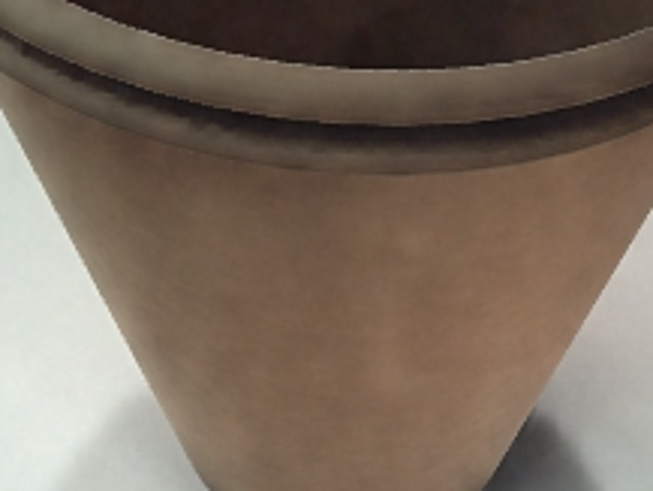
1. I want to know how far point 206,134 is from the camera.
75 mm.
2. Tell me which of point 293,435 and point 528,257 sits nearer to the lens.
Point 528,257.
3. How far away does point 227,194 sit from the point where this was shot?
84 mm.
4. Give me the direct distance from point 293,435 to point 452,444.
20 mm.
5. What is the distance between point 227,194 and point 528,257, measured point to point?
26 mm.
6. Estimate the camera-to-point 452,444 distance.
130 mm.
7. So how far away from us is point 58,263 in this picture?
193 mm.
